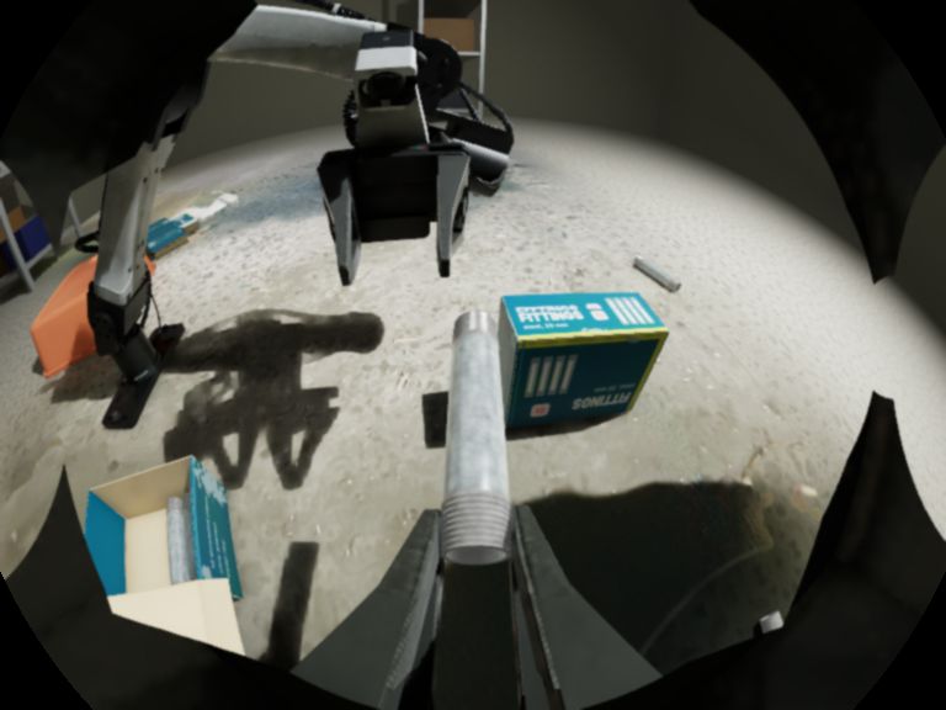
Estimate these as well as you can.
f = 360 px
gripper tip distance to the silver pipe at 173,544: 12 inches
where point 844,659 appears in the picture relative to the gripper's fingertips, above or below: below
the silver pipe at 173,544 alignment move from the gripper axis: 10 inches to the left, 6 inches down
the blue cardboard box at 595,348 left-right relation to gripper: right
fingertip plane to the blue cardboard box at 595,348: 7 inches
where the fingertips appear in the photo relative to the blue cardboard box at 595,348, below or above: below
